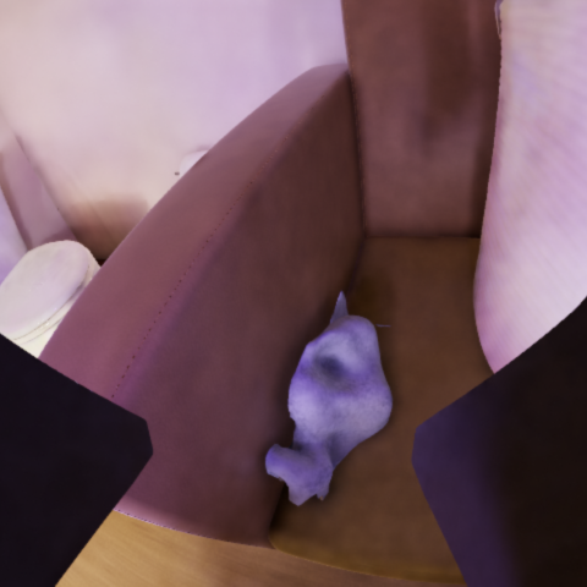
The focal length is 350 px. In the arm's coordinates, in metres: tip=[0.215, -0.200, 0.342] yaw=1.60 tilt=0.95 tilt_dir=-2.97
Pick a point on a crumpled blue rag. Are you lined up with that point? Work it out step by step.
Crumpled blue rag: pixel (355, 407)
Where the gripper would land if lowered straight down: (360, 528)
Offset right in the image ≈ 0.005 m
Offset up in the image ≈ 0.110 m
Image right, in the arm's axes = (cos(yaw), sin(yaw)) = (cos(1.60), sin(1.60)) = (-0.029, 1.000)
Image up, in the arm's axes = (-sin(yaw), cos(yaw)) = (-1.000, -0.029)
Move = offset right · image right + offset up · image up = 0.005 · (-0.029, 1.000) + 0.110 · (-1.000, -0.029) = (-0.110, 0.002) m
Goal = tip + move = (0.215, -0.200) + (-0.110, 0.002) = (0.105, -0.198) m
Distance to move = √((-0.110)² + 0.002²) = 0.110 m
Lined up (within 0.02 m)? 0.110 ≥ 0.02, so no
